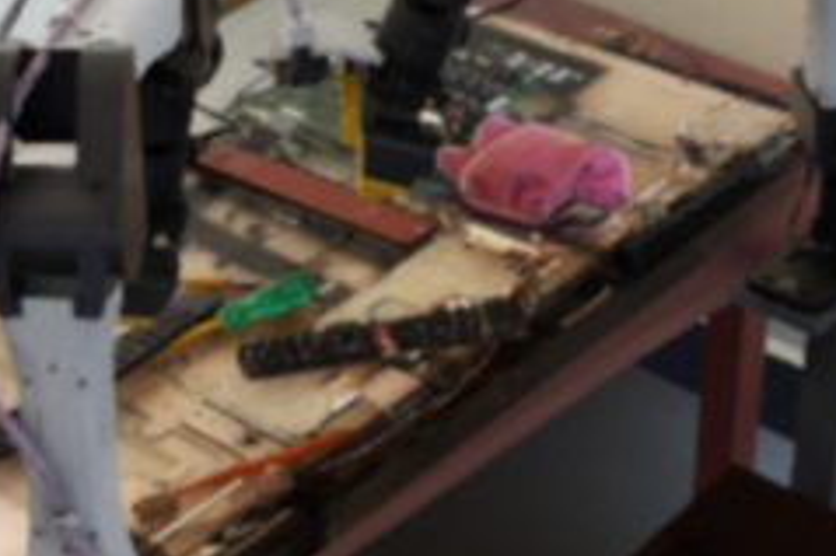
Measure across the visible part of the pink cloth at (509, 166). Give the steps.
True size ~ 16.1 cm
Opposite edges: (447, 149), (625, 200)
Apparent size = sqrt((625 - 447)**2 + (200 - 149)**2) = 185 px
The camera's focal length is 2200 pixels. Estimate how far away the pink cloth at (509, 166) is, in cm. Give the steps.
Depth = focal length * true size / apparent size = 2200 * 16.1 / 185 = 191.5 cm
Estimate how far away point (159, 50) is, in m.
1.33
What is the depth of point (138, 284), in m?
1.49
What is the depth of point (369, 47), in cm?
159.8
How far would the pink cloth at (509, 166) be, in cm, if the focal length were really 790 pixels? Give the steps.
Depth = focal length * true size / apparent size = 790 * 16.1 / 185 = 68.8 cm
